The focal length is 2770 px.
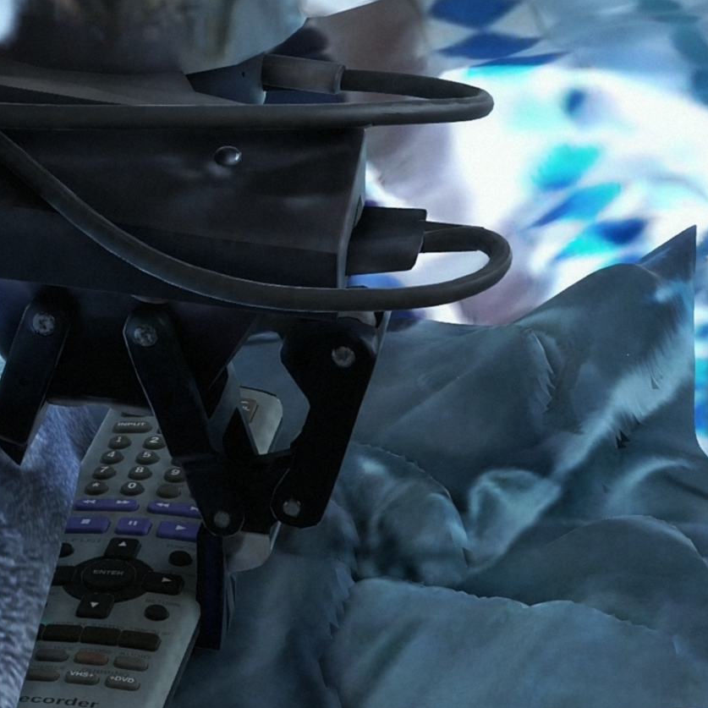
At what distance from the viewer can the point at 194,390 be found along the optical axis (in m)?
0.68

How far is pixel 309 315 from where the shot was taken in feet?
1.88

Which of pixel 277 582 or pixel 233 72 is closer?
pixel 233 72

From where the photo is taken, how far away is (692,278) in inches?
34.55

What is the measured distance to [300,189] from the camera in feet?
1.87

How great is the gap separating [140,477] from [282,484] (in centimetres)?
8.9

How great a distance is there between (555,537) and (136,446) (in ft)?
0.42

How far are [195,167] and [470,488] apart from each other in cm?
22.2

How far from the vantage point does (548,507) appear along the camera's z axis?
756 mm

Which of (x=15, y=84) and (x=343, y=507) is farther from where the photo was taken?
(x=343, y=507)

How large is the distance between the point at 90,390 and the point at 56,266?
4.77 inches

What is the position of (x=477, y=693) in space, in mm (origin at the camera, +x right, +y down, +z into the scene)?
(31, 86, 699)

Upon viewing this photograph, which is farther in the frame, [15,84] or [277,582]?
[277,582]

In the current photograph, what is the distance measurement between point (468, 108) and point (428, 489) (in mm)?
192

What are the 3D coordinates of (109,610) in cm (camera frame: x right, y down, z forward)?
(-6.3, 6.6, 71.2)

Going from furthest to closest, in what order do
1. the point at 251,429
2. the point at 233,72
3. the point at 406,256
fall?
1. the point at 251,429
2. the point at 233,72
3. the point at 406,256

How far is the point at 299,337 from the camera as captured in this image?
0.67 meters

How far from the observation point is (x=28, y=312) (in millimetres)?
678

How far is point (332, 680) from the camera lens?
725 mm

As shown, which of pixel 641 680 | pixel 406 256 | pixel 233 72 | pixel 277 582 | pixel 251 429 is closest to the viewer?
pixel 406 256

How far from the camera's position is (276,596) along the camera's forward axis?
0.75m

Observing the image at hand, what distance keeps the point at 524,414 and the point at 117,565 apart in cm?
13.3

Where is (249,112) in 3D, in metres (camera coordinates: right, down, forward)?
(-0.022, -0.050, 0.570)
